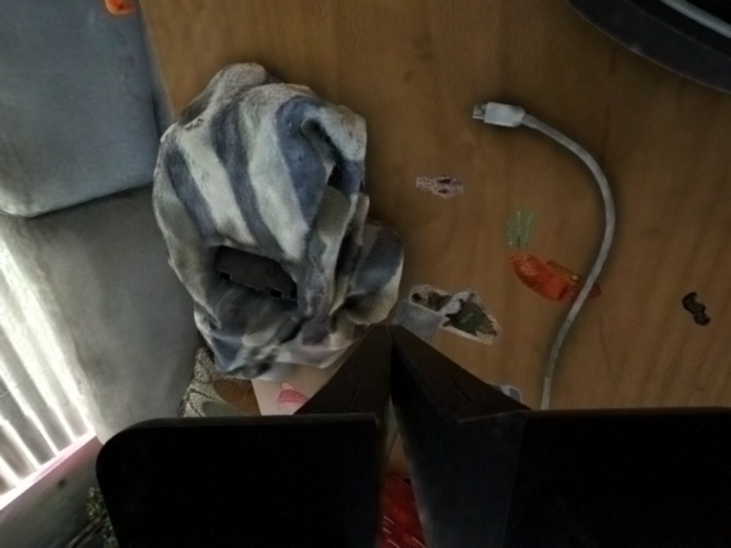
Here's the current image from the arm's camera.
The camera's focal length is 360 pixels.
Question: What distance separates the gray patterned cloth near (248, 132) from the white cable near (512, 112)?
(a) 2.6 in (b) 5.2 in
Answer: (b) 5.2 in

Question: From where the camera stands, is the white cable near (512, 112) or the surface at (599, 18) closer?
(a) the white cable near (512, 112) (b) the surface at (599, 18)
Answer: (b) the surface at (599, 18)

Question: which one closer to camera, the gray patterned cloth near (248, 132) or the surface at (603, 429)?
(a) the surface at (603, 429) (b) the gray patterned cloth near (248, 132)
Answer: (a) the surface at (603, 429)

Question: At what distance from the camera does the surface at (82, 365) appear?
(a) 85.7 in (b) 42.5 in
Answer: (b) 42.5 in

